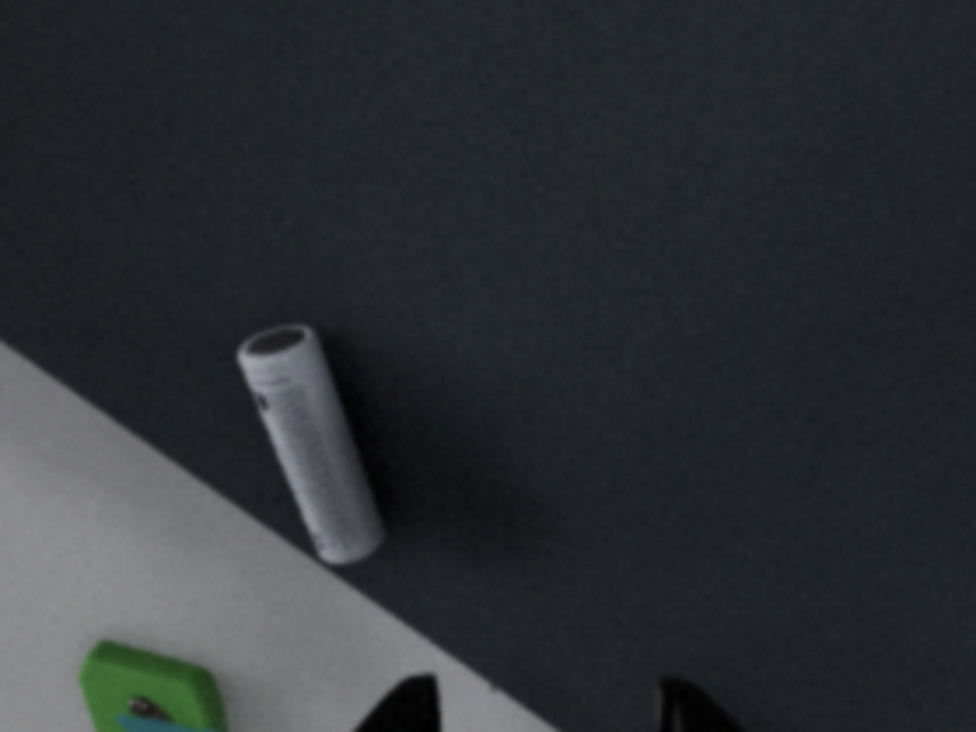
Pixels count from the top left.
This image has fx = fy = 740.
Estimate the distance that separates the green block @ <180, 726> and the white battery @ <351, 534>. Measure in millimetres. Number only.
115

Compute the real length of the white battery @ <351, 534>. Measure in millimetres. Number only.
50

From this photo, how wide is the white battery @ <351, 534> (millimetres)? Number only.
13

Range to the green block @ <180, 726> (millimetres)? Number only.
216

